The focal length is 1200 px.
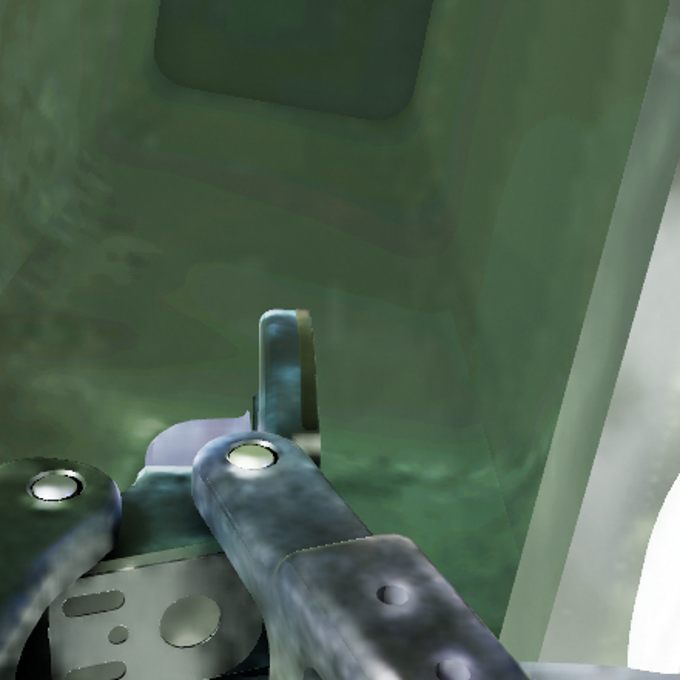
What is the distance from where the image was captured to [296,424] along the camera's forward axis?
134mm

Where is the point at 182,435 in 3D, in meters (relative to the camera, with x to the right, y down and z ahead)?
(-0.018, 0.010, 0.136)

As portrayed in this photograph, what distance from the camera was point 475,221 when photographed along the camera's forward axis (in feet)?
2.12

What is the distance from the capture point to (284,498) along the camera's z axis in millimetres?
115

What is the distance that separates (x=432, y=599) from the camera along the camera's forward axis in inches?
3.76

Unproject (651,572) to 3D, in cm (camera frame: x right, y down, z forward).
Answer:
(5.0, 3.7, 20.3)

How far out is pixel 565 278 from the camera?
18.37 inches

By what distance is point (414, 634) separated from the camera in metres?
0.09

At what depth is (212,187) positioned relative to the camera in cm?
75.5

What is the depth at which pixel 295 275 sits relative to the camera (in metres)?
0.66

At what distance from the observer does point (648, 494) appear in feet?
0.79
